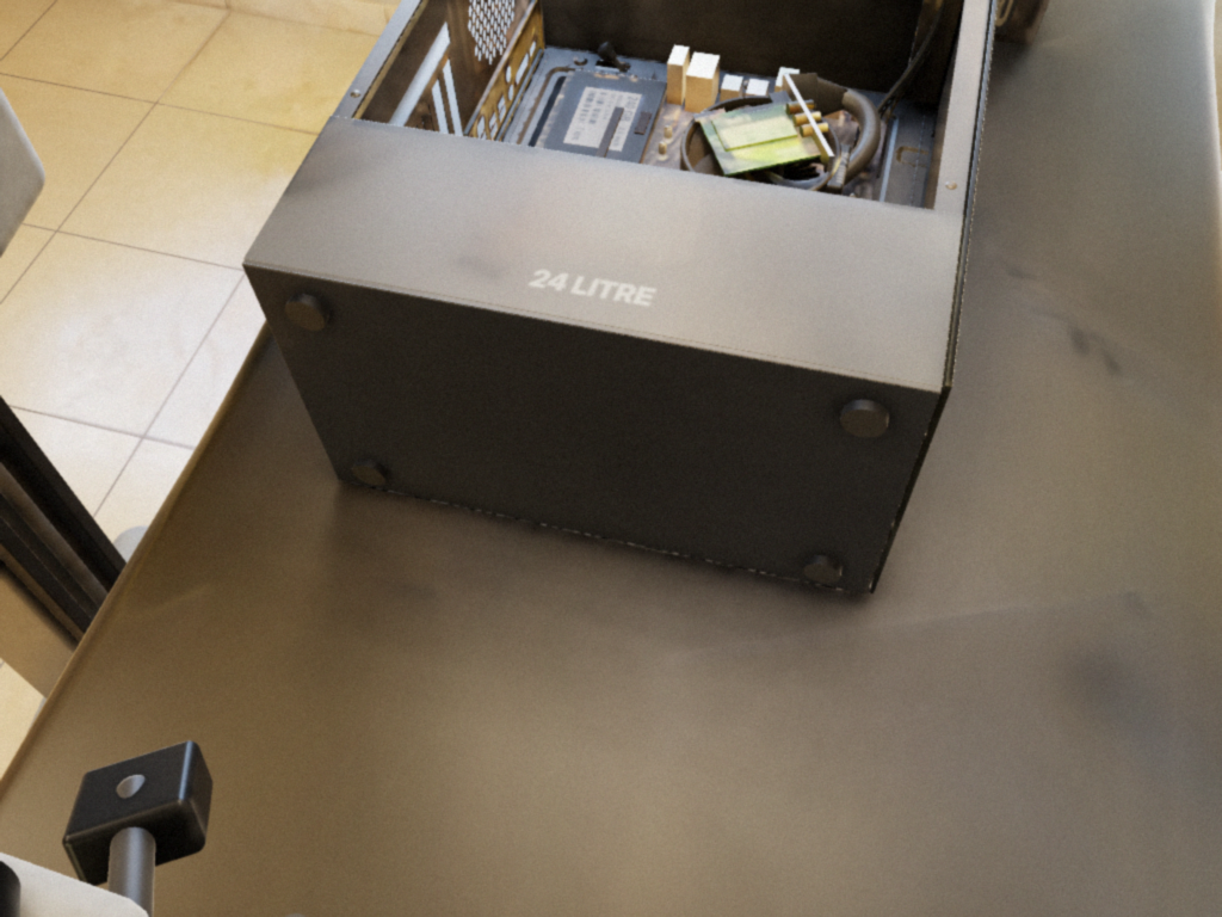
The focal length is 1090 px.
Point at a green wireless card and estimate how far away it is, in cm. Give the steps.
Location: (750, 136)
Opposite edges: (717, 162), (820, 116)
Span in the image = sqrt((820 - 717)^2 + (162 - 116)^2) = 113 px
Actual span ≈ 7.7 cm
Depth = focal length * actual span / span in the image = 1090 * 7.7 / 113 = 74.3 cm
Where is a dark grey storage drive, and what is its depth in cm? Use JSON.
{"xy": [599, 94], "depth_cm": 80.7}
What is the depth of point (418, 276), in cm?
48.9
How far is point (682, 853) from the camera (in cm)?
53.1
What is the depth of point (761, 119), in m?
0.709
